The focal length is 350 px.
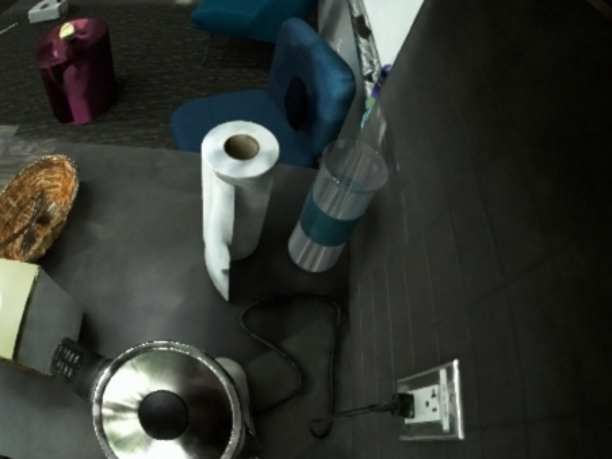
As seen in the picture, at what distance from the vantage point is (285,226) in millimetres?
608

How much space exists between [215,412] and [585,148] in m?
0.303

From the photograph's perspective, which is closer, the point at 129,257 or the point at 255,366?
the point at 255,366

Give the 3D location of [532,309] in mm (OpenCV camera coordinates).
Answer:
(146, 49, 190)

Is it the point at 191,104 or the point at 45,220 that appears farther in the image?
the point at 191,104

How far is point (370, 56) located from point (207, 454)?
1182mm

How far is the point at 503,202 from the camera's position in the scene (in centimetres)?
23.6

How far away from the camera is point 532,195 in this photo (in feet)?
0.672

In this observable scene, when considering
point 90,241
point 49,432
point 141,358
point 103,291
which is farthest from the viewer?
point 90,241

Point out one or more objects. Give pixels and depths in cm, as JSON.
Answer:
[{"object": "paper towel roll", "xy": [240, 218], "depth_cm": 45.0}, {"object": "clear container", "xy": [344, 194], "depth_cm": 40.6}, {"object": "pouf", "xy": [64, 76], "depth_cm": 142.4}, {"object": "black cable", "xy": [293, 394], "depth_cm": 45.6}, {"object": "steel electric kettle", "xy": [175, 419], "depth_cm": 21.2}, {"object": "power plug", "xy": [402, 406], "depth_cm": 28.7}]

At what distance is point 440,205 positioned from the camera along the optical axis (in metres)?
0.327

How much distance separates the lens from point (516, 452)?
0.167 metres

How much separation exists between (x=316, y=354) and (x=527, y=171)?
15.54 inches

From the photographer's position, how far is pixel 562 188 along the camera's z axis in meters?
0.178

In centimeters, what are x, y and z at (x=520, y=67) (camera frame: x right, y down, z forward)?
(16.4, -13.1, 22.0)

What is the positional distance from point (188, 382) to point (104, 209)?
43.8 centimetres

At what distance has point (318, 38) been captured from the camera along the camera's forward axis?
1082 mm

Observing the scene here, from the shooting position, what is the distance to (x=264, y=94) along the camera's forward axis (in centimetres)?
143.9
